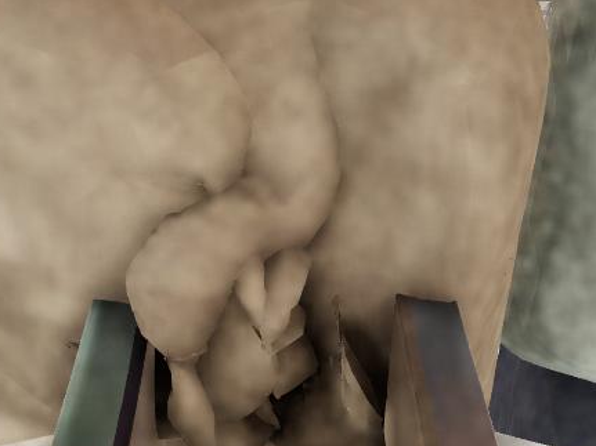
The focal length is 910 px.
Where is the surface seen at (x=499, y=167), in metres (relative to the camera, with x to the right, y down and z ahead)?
(0.021, -0.006, 0.097)

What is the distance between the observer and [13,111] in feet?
0.310

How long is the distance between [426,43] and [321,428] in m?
0.045

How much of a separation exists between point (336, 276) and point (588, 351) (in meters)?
0.105

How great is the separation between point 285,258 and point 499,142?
0.026 metres

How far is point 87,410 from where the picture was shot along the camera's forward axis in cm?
8.6

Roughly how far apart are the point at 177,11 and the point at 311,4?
0.016m

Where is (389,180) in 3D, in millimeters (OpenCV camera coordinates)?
(10, -5, 100)

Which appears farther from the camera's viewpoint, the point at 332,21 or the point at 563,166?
the point at 563,166

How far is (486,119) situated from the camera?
0.095 meters

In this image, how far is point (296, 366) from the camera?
0.350 ft

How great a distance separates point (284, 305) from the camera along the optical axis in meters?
0.101

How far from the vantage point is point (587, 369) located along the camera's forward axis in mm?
196

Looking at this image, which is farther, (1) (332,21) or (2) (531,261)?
(2) (531,261)

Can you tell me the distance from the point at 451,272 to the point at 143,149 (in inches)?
1.41

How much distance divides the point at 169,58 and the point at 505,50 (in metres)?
0.036

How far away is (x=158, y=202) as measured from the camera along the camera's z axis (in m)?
0.095

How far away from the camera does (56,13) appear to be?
0.096 m

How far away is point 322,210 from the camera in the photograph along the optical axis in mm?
103

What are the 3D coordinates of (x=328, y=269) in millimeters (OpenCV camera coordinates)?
(3, 5, 105)

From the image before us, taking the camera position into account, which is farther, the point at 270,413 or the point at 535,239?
the point at 535,239
